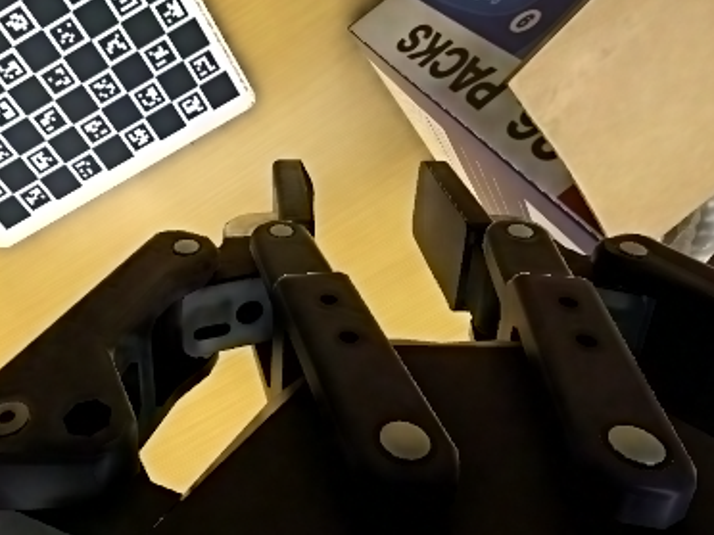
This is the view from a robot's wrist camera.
<question>What's the camera depth reading for the spot at [580, 346]? A rough figure will do.</question>
<answer>I'd say 10 cm.</answer>
<question>If you stretched a string from the spot at [528, 234] straight to the spot at [599, 16], how long would it be? A rough figure will do.</question>
<answer>My estimate is 8 cm.</answer>
<question>The spot at [235, 117] or the spot at [599, 16], which one's closer?</question>
<answer>It looks like the spot at [599, 16] is nearer.</answer>
<question>Of the two, the spot at [56, 472] and the spot at [528, 234], which one is farther back?</question>
<answer>The spot at [528, 234] is more distant.</answer>
<question>I'd like the distance from the camera to the spot at [511, 263]. A rough figure will do.</question>
<answer>About 12 cm from the camera.</answer>
<question>How far from the camera would you say the spot at [121, 179] is? A rough figure will do.</question>
<answer>Depth: 41 cm.</answer>
